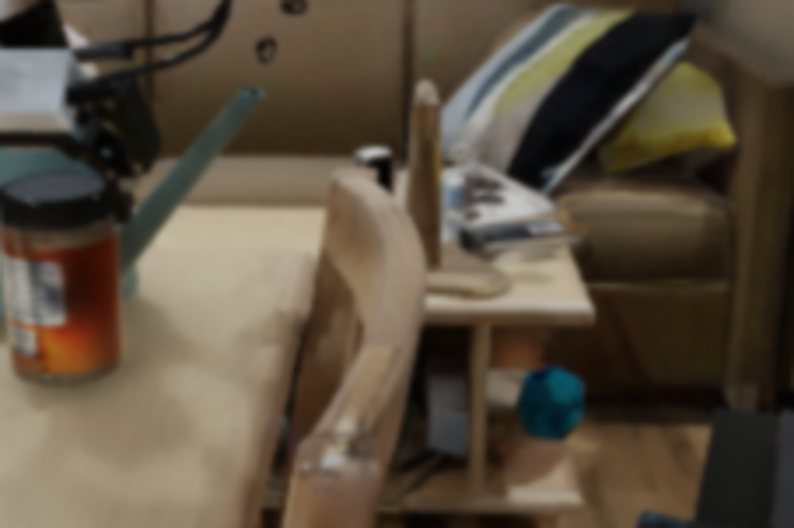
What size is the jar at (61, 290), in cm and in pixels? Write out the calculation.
True span ≈ 10.5 cm
Opposite edges: (58, 231), (68, 387)
Span in the image = sqrt((68 - 58)^2 + (387 - 231)^2) = 156 px
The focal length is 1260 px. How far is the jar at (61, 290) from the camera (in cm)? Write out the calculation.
Distance from the camera = focal length * true span / span in the image = 1260 * 10.5 / 156 = 84.8 cm
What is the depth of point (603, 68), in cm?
245.0
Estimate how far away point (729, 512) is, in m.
0.603
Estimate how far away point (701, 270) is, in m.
2.360
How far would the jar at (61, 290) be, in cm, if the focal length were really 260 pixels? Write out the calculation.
Distance from the camera = focal length * true span / span in the image = 260 * 10.5 / 156 = 17.5 cm
